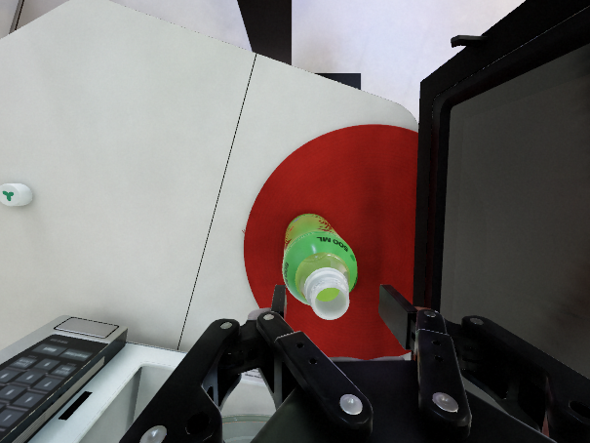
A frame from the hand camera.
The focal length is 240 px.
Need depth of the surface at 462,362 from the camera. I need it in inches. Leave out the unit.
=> 4.2
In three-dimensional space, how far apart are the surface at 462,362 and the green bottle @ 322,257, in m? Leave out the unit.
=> 0.104
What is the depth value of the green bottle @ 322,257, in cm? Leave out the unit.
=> 18.9
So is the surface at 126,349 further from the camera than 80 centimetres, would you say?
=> Nope
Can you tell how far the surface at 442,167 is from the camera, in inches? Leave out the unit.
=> 10.6
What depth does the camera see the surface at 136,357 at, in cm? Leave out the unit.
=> 33.7
